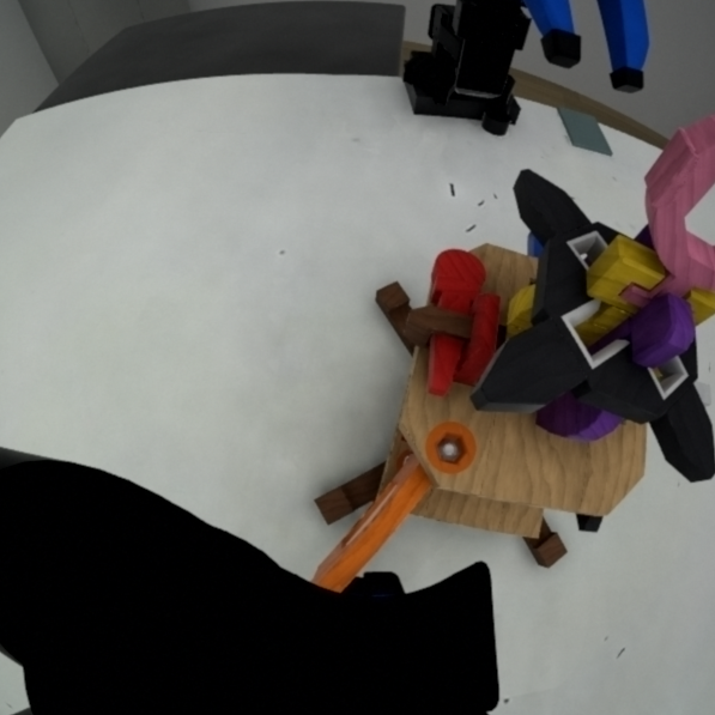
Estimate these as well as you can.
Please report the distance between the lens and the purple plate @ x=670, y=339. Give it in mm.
53 mm.

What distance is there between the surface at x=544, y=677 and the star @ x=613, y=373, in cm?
20.1 cm.

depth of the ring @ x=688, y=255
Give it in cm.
4.7 cm.

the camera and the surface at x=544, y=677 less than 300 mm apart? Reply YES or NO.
YES.

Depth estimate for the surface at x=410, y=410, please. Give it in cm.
10.6 cm.

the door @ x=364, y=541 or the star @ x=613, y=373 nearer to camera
The star.

